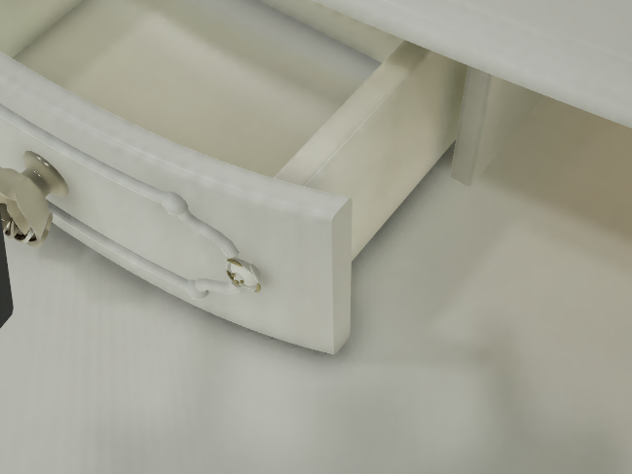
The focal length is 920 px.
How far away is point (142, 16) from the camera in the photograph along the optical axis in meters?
0.337

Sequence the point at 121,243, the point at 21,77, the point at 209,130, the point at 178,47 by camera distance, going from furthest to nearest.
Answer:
the point at 178,47 → the point at 209,130 → the point at 121,243 → the point at 21,77

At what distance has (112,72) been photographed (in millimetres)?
321

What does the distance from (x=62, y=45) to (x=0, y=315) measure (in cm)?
24.8

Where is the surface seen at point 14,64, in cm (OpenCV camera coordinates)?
(-7.6, -4.4, 23.7)

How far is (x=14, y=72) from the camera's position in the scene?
0.771 feet

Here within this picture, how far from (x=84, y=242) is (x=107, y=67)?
71 millimetres

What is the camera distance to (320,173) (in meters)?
0.227

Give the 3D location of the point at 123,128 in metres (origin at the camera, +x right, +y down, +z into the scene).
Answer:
(-0.046, -0.026, 0.224)

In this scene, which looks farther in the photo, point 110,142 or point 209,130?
point 209,130

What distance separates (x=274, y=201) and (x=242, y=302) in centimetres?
5.3

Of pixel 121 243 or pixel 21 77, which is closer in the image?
pixel 21 77

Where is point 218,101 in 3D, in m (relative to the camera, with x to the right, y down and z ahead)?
(-0.033, -0.045, 0.313)

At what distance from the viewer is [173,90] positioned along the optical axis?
316mm

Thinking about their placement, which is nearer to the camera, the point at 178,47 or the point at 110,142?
the point at 110,142

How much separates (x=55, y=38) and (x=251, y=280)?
14.6cm

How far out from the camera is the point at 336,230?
0.214 metres

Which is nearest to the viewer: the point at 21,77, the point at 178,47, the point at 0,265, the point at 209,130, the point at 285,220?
the point at 0,265

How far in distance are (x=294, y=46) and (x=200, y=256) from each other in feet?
0.362

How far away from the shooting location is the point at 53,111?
0.749 feet

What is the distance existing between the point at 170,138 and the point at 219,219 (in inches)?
3.44

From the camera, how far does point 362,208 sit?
10.42 inches

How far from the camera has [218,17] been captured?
1.100 ft
